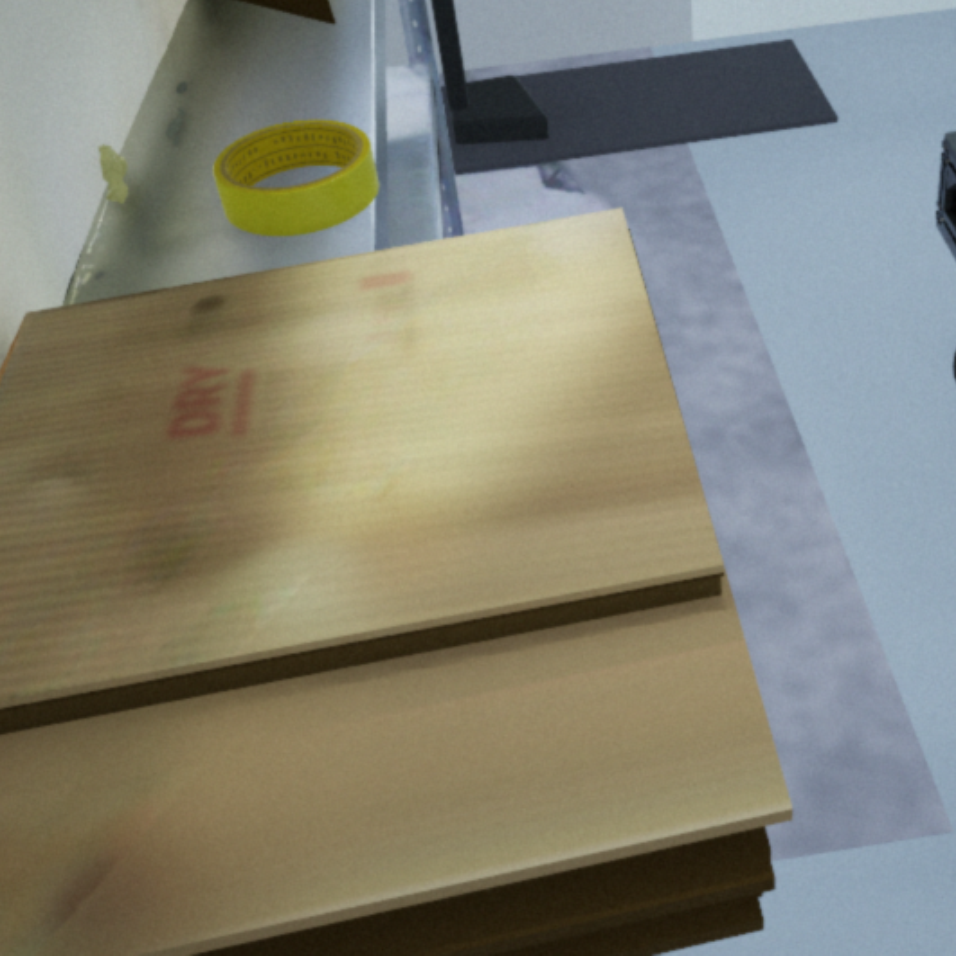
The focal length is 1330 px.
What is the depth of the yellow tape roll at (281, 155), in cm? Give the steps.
Physical size ≈ 9.7 cm
Opposite edges: (219, 197), (374, 158)
Apparent size = √((374 − 219)² + (197 − 158)²) = 160 px
Depth = focal length × physical size ÷ apparent size = 1330 × 9.7 ÷ 160 = 80.6 cm
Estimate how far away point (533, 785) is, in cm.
43.3
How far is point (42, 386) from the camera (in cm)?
60.7
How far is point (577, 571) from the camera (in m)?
0.483
